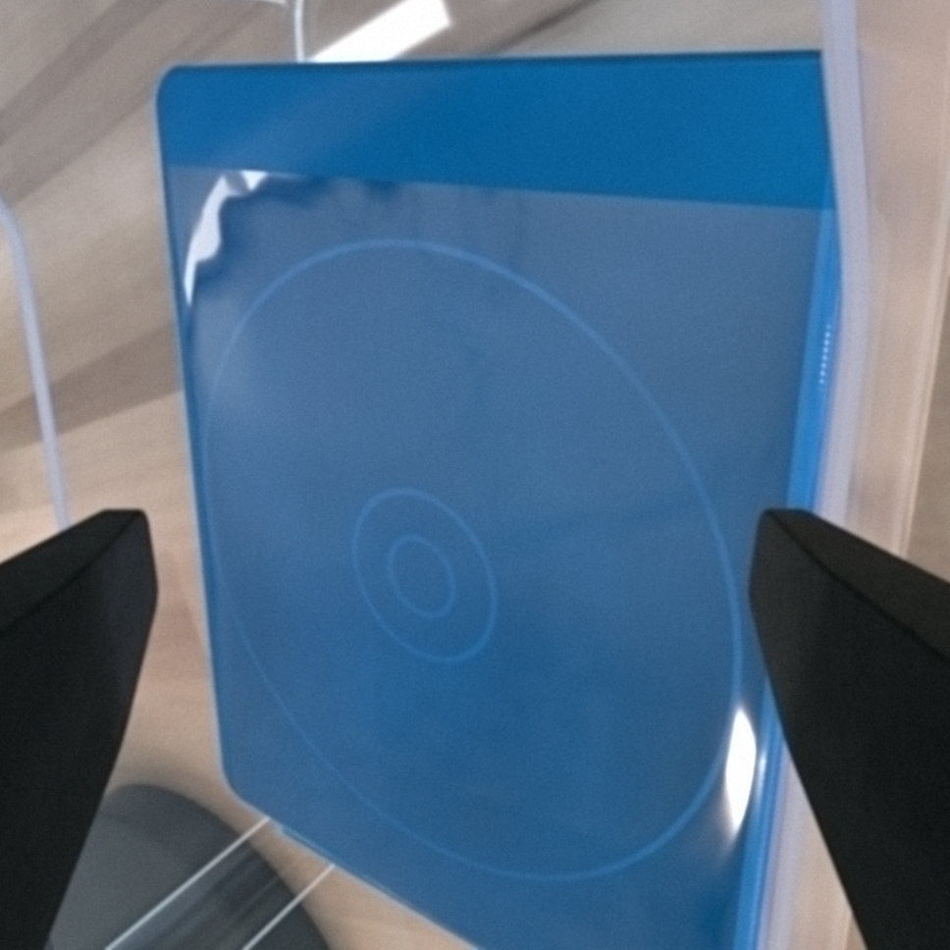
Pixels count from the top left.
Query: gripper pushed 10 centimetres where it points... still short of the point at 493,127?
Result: No.
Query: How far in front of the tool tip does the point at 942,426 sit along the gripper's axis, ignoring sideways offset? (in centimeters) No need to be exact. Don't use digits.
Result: Eight centimetres.
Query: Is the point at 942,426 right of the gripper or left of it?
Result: Right.
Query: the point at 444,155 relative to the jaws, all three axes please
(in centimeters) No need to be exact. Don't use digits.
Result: Left: zero centimetres, up: two centimetres and forward: eight centimetres.
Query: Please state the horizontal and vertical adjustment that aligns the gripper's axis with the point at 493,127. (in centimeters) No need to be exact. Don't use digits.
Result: Right: one centimetre and up: three centimetres.
